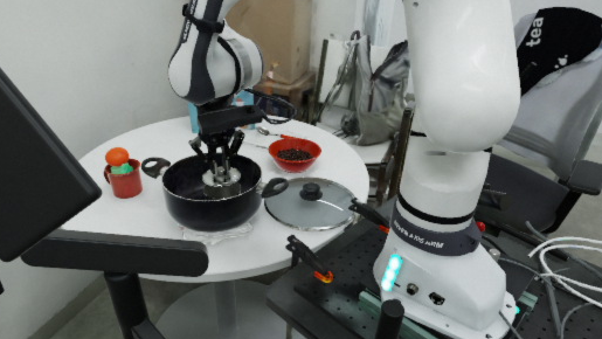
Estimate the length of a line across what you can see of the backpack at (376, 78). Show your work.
Physical span: about 40.4 cm
Edge pixels: (351, 135), (391, 47)
Apparent span = sqrt((391 - 351)^2 + (135 - 47)^2) = 97 px
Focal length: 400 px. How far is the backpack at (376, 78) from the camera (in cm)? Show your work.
Depth = focal length * physical span / apparent span = 400 * 40.4 / 97 = 166.6 cm
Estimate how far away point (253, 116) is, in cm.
80.7
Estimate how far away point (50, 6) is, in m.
1.28
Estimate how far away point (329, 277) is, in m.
0.72
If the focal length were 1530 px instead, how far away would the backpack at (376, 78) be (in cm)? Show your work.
Depth = focal length * physical span / apparent span = 1530 * 40.4 / 97 = 637.2 cm
